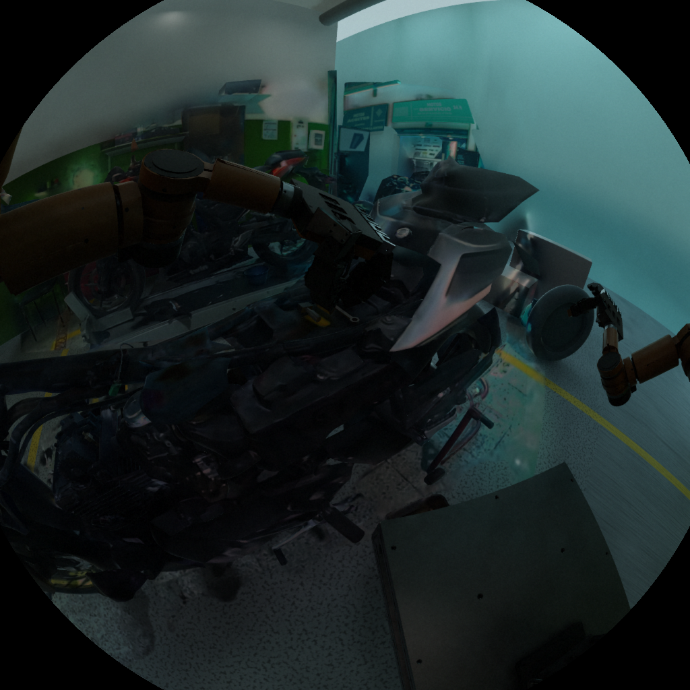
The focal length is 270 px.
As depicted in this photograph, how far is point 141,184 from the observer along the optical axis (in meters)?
0.198

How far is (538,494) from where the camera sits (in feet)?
1.464

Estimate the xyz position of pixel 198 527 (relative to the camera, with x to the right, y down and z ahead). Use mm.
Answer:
(-239, 298, 322)

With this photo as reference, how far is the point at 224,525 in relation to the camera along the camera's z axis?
0.360 metres

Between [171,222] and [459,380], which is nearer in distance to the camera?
[171,222]

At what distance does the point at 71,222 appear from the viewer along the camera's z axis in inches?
5.26

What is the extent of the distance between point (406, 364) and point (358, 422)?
0.602 feet

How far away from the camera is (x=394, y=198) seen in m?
0.567

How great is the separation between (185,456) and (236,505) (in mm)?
133

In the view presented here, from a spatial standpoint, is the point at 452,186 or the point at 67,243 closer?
the point at 67,243

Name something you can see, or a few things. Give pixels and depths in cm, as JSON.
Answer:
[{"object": "black stripped motorcycle", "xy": [119, 506], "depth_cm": 25.0}, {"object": "dark curved tube", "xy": [80, 392], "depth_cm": 21.2}]

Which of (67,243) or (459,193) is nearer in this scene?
(67,243)

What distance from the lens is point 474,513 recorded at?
0.435m

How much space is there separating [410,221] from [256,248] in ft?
5.268

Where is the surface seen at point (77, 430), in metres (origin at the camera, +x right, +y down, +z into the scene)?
(-0.420, 0.134, 0.255)

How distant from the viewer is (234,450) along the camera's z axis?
0.319m

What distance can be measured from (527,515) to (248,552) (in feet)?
2.133

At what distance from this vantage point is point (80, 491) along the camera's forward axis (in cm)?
21.7
